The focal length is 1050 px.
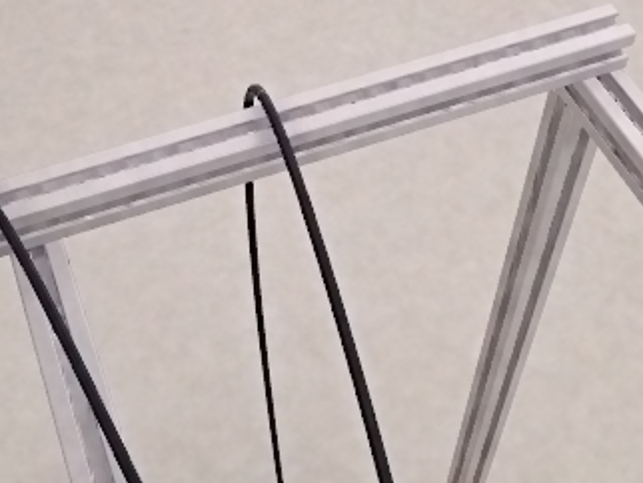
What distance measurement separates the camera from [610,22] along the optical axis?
0.436 m

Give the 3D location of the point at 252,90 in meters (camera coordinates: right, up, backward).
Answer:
(-0.027, 0.059, -0.407)

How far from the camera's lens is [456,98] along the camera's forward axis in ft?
1.382

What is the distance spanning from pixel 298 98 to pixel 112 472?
6.16 inches

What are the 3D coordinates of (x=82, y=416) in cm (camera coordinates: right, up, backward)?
(-8.0, -5.9, -35.1)

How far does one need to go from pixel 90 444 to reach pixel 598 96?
243 millimetres

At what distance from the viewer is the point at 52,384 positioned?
351mm

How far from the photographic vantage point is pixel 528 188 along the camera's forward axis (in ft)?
1.694

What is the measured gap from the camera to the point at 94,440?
34.6 cm

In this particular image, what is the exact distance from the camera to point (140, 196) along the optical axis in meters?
0.391

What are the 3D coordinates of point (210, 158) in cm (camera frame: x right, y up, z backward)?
(-4.1, 3.1, -38.4)

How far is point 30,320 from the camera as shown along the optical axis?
1.199ft

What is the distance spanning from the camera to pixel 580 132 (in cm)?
47.7

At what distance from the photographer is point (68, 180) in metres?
0.383
